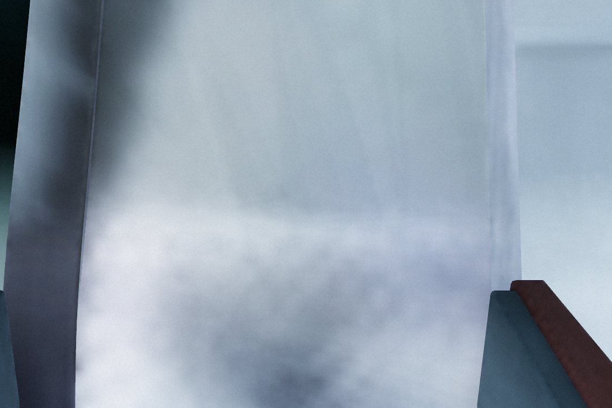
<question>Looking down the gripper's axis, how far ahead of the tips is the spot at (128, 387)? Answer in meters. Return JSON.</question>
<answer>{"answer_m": 0.018}</answer>
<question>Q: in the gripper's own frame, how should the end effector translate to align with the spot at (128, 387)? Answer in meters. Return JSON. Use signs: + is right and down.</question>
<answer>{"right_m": -0.022, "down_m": 0.026}</answer>
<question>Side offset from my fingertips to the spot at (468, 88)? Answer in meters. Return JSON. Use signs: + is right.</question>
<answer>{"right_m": 0.040}</answer>
